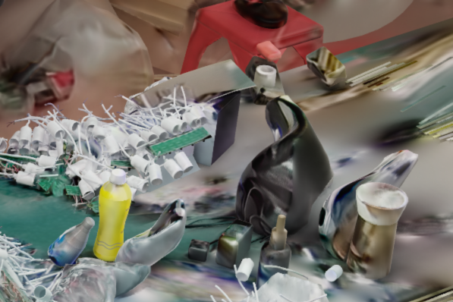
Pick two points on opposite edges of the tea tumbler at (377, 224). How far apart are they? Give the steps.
Physical size ≈ 20.8 cm
Endpoints: (370, 279), (383, 182)
Apparent size = sqrt((383 - 370)^2 + (279 - 182)^2) = 98 px
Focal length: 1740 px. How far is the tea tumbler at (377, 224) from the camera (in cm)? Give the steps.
Distance from the camera = focal length * physical size / apparent size = 1740 * 20.8 / 98 = 369.3 cm
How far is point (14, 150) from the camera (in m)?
3.96
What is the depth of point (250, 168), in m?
3.88
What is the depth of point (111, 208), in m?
3.60
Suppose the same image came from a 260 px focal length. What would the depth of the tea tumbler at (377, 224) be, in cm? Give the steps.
Distance from the camera = focal length * physical size / apparent size = 260 * 20.8 / 98 = 55.2 cm
